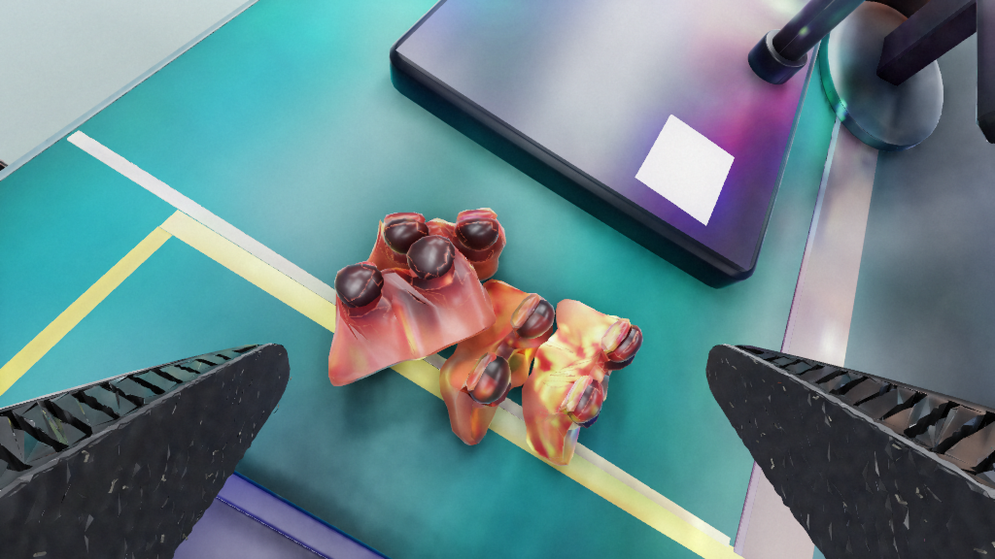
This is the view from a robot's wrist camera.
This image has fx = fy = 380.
How far must the end effector travel sideways and vertically to aim directly at the reddish flared toy near (406,323)? A rough figure will do.
4 cm left, 2 cm down
Approach-axis distance from fingertips to the reddish flared toy near (406,323), please. A rough figure will do.
5 cm
What forward advance puts the fingertips level with the point at (151,163)? A rough figure will do.
11 cm
What's the planar correction from the current tool axis to the point at (151,163)? A rough figure will do.
18 cm left, 3 cm up
What about the point at (760,490), within 40 cm of the jaw tips?
Yes
Which way should you move, and how far in each direction, so you point directly at the point at (382,518)? A rough figure will do.
5 cm left, 11 cm down
